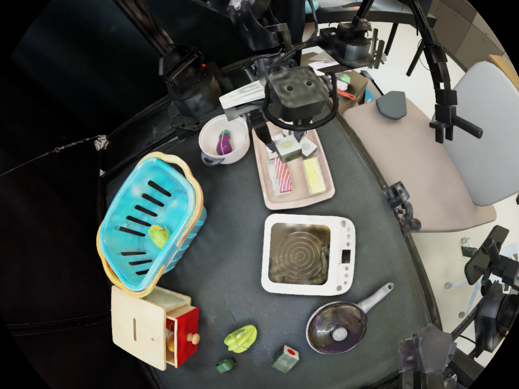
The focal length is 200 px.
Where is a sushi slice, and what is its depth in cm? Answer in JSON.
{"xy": [287, 151], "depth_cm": 30.9}
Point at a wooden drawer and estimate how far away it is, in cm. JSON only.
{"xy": [146, 319], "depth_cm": 27.4}
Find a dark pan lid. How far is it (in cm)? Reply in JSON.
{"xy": [345, 320], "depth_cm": 28.7}
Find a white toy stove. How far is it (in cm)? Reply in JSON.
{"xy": [319, 266], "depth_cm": 33.6}
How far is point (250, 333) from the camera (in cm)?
31.5
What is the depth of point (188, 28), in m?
0.408
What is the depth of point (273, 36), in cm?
16.0
